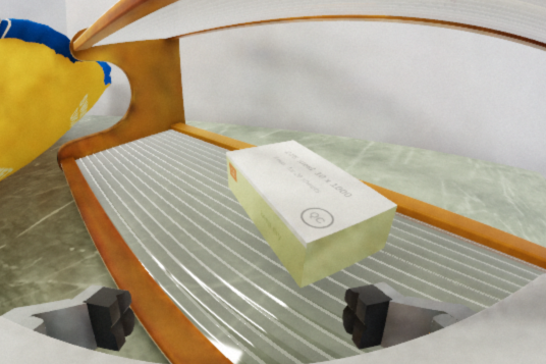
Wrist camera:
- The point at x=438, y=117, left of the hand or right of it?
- right
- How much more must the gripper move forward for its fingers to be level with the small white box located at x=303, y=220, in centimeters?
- approx. 3.1 cm
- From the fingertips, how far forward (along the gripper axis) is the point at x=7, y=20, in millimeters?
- approx. 50 mm
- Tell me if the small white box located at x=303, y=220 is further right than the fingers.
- yep
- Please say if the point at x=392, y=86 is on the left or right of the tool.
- right
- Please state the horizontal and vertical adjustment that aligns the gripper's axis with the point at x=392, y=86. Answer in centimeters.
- right by 22.2 cm, up by 17.6 cm
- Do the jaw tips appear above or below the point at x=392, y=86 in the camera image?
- below
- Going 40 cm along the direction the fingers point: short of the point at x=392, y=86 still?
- nope
